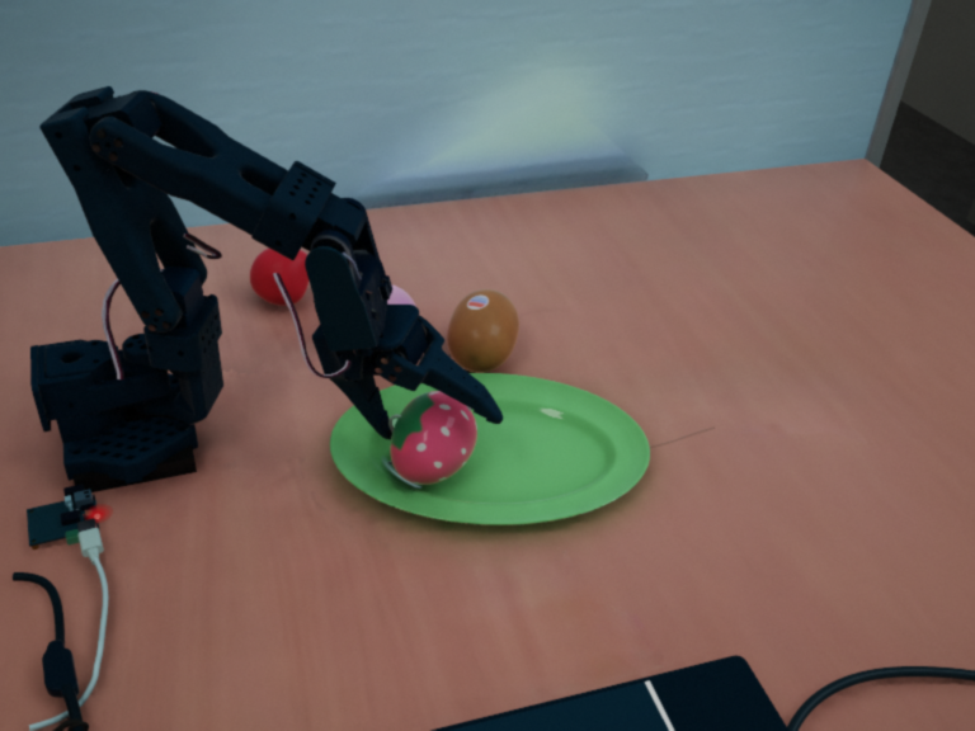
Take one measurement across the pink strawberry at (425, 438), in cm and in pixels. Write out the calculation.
True size: about 5.7 cm
Opposite edges: (402, 409), (454, 474)
Apparent size = sqrt((454 - 402)^2 + (474 - 409)^2) = 83 px
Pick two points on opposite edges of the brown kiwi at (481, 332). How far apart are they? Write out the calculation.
True size: about 7.1 cm
Opposite edges: (469, 371), (496, 290)
Apparent size = sqrt((496 - 469)^2 + (371 - 290)^2) = 85 px
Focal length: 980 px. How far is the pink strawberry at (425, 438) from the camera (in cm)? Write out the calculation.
Distance from the camera = focal length * true size / apparent size = 980 * 5.7 / 83 = 67.3 cm
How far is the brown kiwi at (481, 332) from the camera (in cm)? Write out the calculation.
Distance from the camera = focal length * true size / apparent size = 980 * 7.1 / 85 = 81.9 cm
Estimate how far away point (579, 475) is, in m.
0.700
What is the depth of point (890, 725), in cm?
55.2
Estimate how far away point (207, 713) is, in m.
0.536
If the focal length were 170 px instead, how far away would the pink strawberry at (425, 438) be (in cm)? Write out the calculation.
Distance from the camera = focal length * true size / apparent size = 170 * 5.7 / 83 = 11.7 cm
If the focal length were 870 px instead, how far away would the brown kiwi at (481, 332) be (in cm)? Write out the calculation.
Distance from the camera = focal length * true size / apparent size = 870 * 7.1 / 85 = 72.7 cm
